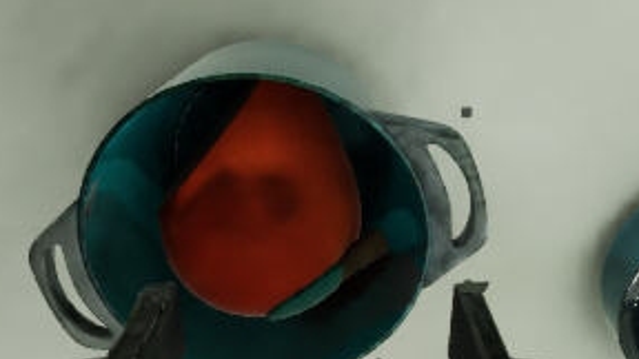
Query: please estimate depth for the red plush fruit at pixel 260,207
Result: 194 millimetres.
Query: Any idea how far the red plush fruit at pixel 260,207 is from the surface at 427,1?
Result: 112 millimetres.
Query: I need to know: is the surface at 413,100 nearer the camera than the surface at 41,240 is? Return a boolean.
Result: False
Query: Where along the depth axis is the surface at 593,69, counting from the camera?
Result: 248 millimetres.
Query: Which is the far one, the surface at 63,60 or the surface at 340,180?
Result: The surface at 63,60.
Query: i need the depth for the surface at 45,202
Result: 273 millimetres.
